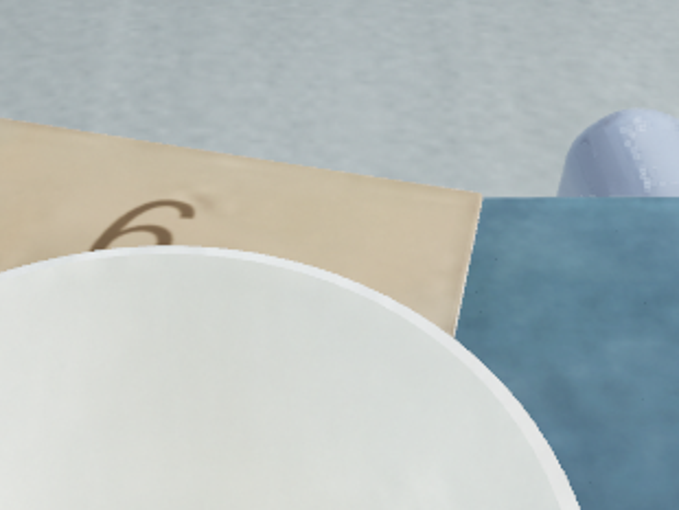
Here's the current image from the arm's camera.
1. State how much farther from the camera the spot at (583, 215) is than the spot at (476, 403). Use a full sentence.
The spot at (583, 215) sits deeper in the scene than the spot at (476, 403), by 20.4 centimetres.
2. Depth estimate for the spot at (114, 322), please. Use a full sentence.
Relative to the camera, the spot at (114, 322) sits at a depth of 10.7 centimetres.
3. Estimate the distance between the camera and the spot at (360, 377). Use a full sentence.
The distance between the lens and the spot at (360, 377) is 10.5 centimetres.
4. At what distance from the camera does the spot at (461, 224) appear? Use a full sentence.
The spot at (461, 224) sits 20.1 centimetres from the camera.
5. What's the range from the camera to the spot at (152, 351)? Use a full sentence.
Relative to the camera, the spot at (152, 351) sits at a depth of 11.0 centimetres.
